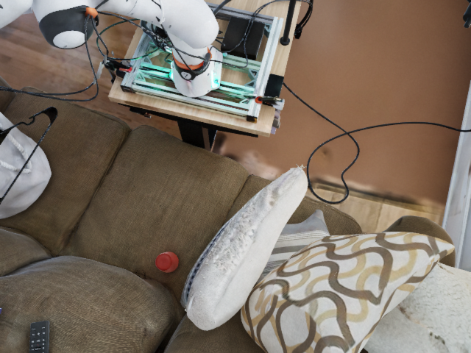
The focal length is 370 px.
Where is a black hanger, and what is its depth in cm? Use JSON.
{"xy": [54, 115], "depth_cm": 131.7}
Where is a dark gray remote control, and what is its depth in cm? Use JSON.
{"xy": [35, 346], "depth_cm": 92.2}
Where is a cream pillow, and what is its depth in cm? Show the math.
Location: (236, 276)
Endpoints: (195, 324), (286, 172)
Span in the image = √((286 - 195)² + (324 - 172)²) = 177 px
Actual span ≈ 48.0 cm
Depth = focal length · actual span / span in the image = 370 · 48.0 / 177 = 100.3 cm
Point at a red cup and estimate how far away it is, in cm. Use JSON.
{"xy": [165, 265], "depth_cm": 130.7}
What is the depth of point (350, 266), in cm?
92.1
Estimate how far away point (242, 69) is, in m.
1.378
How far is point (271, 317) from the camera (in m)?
0.952
